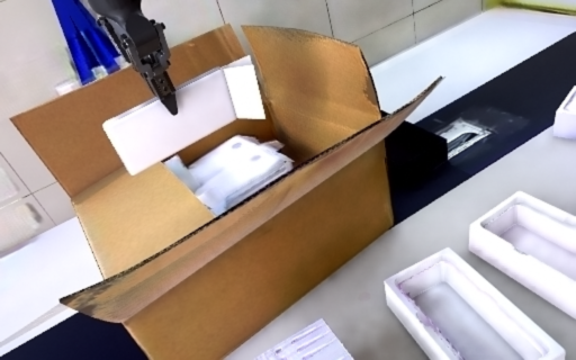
Between the white rectangular package located at <197, 164> and the white box located at <516, 223>, the one that comes first in depth is the white box.
Relative to the surface at <99, 260>, the surface at <307, 19> is further back by 47.4 cm.
Looking at the surface at <452, 25> and the surface at <97, 277>, the camera sits closer to the surface at <97, 277>.
The offset in depth of the surface at <335, 48> relative to the surface at <172, 248> is 22.4 cm.
